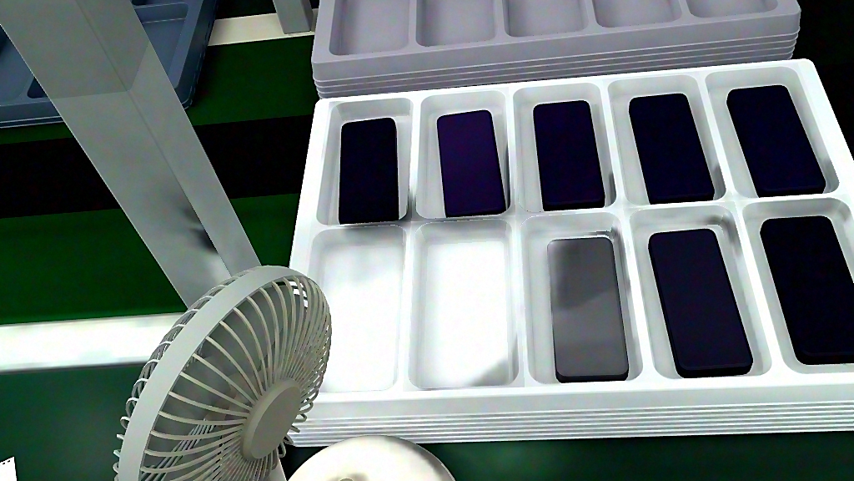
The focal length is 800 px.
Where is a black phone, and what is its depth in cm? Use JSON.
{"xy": [769, 124], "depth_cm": 71.7}
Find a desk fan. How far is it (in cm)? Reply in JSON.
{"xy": [277, 342], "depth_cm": 42.4}
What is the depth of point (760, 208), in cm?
66.2
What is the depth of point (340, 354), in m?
0.645
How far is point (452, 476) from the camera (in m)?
0.599
